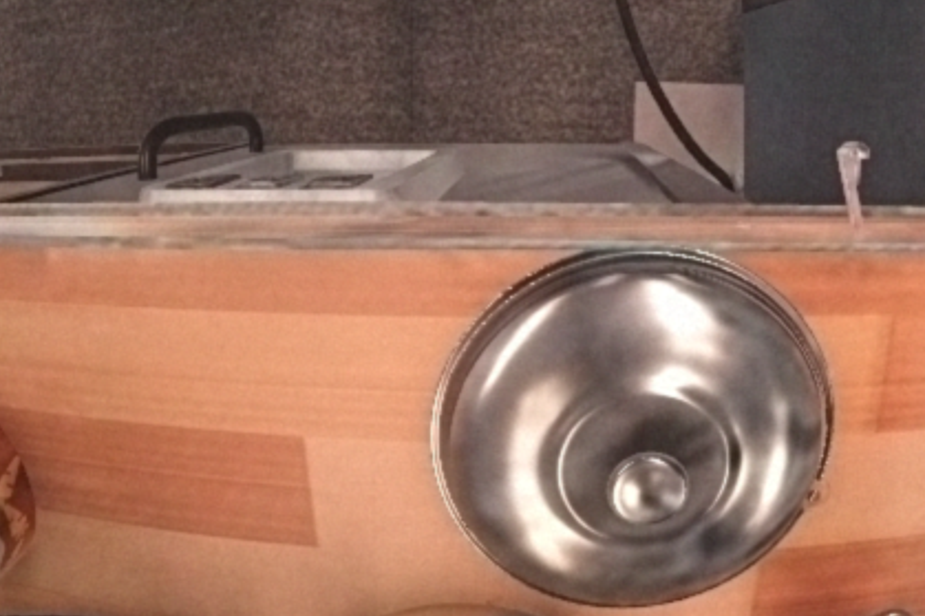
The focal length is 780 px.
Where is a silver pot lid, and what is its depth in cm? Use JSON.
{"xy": [656, 478], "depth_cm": 14.4}
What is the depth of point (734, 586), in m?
0.17
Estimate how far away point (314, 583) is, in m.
0.17
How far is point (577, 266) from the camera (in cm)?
15.8
